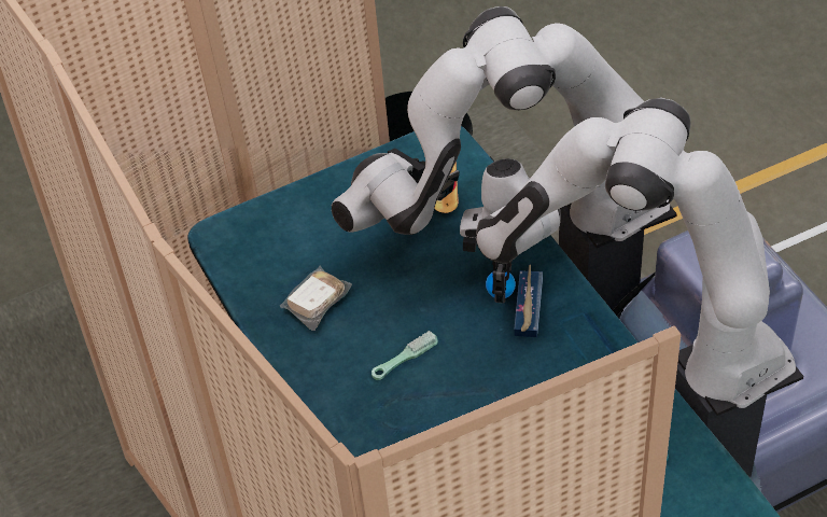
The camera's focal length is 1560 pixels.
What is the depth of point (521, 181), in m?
3.07
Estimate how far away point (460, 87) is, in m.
2.96
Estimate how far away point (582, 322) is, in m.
3.29
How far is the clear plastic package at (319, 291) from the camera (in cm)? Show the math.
Real size ≈ 12.5 cm
Opposite edges: (297, 317), (333, 275)
Apparent size = √((333 - 297)² + (317 - 275)²) = 55 px
Depth = focal length × real size / apparent size = 1560 × 12.5 / 55 = 354.5 cm
